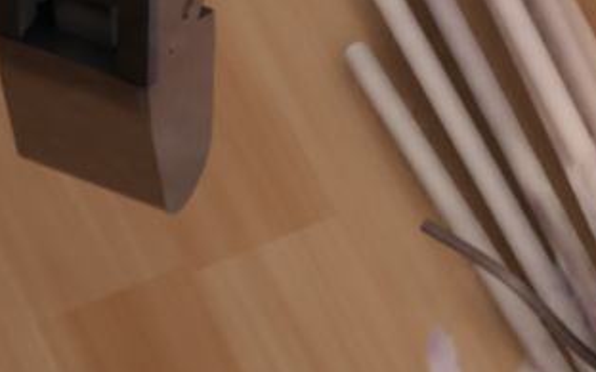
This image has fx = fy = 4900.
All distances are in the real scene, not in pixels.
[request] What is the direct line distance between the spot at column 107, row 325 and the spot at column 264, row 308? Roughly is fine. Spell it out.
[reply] Four centimetres.
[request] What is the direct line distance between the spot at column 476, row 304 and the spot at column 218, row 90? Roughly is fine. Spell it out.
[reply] Ten centimetres.
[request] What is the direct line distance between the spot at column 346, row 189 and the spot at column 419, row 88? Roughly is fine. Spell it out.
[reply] Four centimetres.
